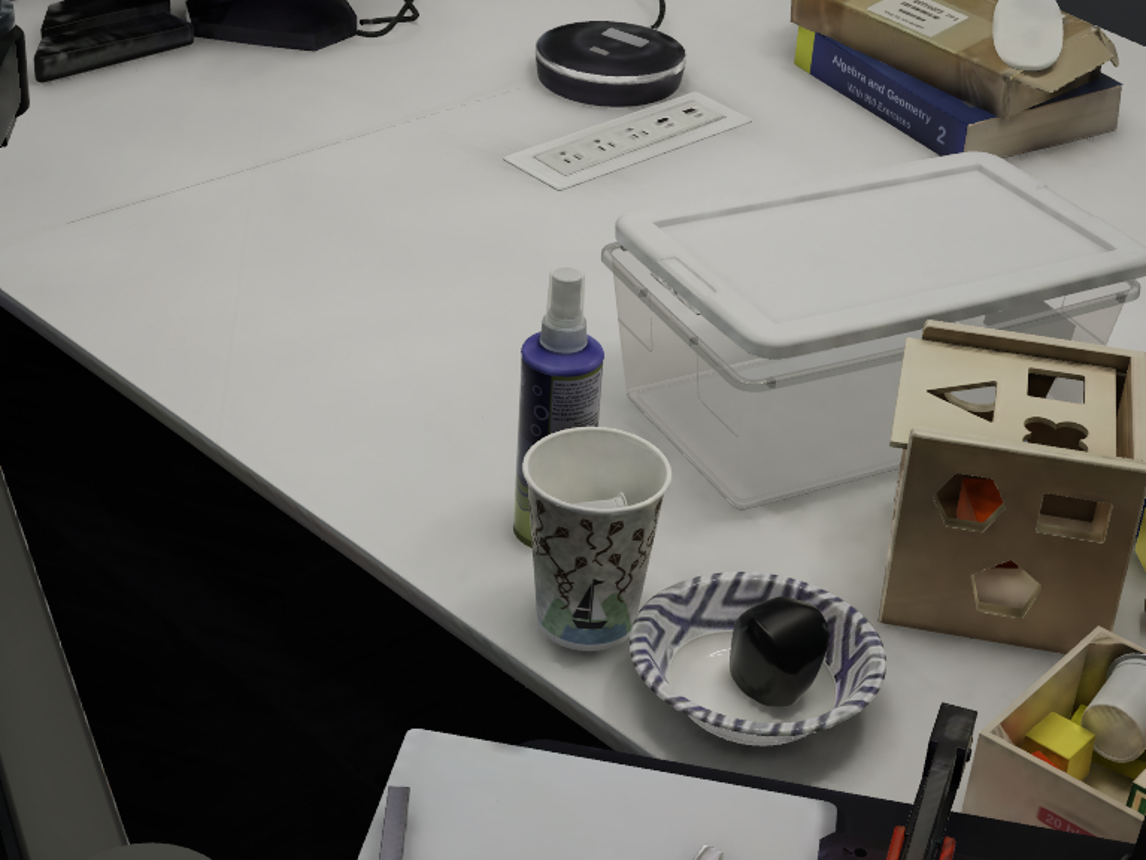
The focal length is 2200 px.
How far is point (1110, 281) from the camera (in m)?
1.507
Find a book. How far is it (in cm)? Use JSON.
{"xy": [1048, 120], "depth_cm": 193.9}
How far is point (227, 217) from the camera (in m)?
1.762
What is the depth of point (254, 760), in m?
2.250
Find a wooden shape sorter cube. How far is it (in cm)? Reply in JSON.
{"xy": [1073, 459], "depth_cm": 127.8}
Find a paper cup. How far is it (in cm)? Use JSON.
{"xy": [606, 577], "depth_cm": 129.0}
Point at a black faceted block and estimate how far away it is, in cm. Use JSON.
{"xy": [793, 638], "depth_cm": 127.4}
